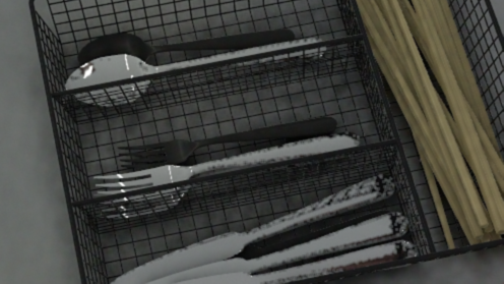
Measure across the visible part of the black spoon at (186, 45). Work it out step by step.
Actual span ≈ 14.4 cm
Edges: (81, 49), (277, 43)
Apparent span = sqrt((277 - 81)^2 + (49 - 43)^2) = 196 px
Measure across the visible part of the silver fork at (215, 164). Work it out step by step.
Actual span ≈ 18.8 cm
Edges: (97, 186), (359, 139)
Apparent span = sqrt((359 - 97)^2 + (186 - 139)^2) = 266 px
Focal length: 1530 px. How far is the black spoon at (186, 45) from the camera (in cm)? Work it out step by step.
Depth = focal length * actual span / apparent span = 1530 * 14.4 / 196 = 112.4 cm
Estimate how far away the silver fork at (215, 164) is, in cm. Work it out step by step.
Depth = focal length * actual span / apparent span = 1530 * 18.8 / 266 = 108.1 cm
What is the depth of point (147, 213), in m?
1.066
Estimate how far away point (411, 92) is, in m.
1.095
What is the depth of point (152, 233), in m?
1.067
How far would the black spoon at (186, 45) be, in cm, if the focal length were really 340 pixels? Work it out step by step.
Depth = focal length * actual span / apparent span = 340 * 14.4 / 196 = 25.0 cm
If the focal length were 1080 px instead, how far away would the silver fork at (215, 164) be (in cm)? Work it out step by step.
Depth = focal length * actual span / apparent span = 1080 * 18.8 / 266 = 76.3 cm
